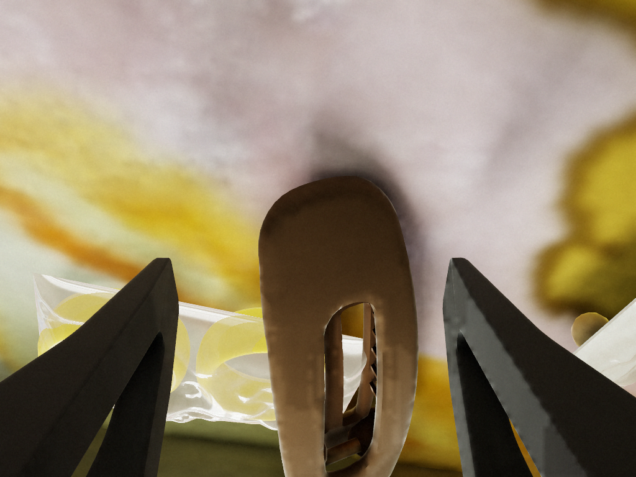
Prompt: camera to the brown oval hair clip at (323, 268) distance pls
A. 13.7cm
B. 50.3cm
C. 26.2cm
Response: A.

Prompt: Depth estimate for the spot at (159, 225), please.
A. 15.2cm
B. 22.5cm
C. 33.2cm
D. 49.0cm
Response: A.

Prompt: When you look at this photo, can you tell me which of the two, the spot at (427, 144) or the spot at (94, 243), is positioned farther away from the camera that took it?
A. the spot at (94, 243)
B. the spot at (427, 144)
Response: A.

Prompt: Which sits closer to the camera, the spot at (493, 237) or the spot at (425, 402), in this frame?
A. the spot at (425, 402)
B. the spot at (493, 237)
Response: B.

Prompt: quick check: the spot at (391, 348) or the spot at (550, 118) closer to cam?
A. the spot at (391, 348)
B. the spot at (550, 118)
Response: B.

Prompt: How far does the spot at (159, 225) sit from the brown oval hair clip at (323, 268)?
A. 8.0cm
B. 4.0cm
Response: B.

